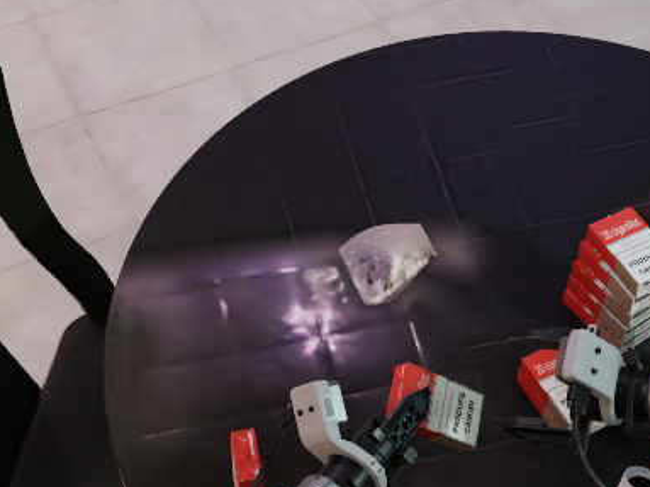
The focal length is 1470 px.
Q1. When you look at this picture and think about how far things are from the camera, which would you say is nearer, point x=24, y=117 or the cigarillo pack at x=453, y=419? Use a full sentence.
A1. Of the cigarillo pack at x=453, y=419 and point x=24, y=117, the one nearer the lens is the cigarillo pack at x=453, y=419.

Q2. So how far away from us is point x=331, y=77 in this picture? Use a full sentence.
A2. From where the picture was taken, point x=331, y=77 is about 1.84 m away.

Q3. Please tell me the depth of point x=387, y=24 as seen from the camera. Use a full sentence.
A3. Looking through the camera, point x=387, y=24 is about 3.06 m away.

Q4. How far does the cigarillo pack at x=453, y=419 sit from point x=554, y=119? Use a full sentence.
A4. A straight line from point x=554, y=119 to the cigarillo pack at x=453, y=419 would be 0.54 m long.

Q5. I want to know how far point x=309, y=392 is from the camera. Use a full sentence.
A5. Point x=309, y=392 sits 1.31 m from the camera.

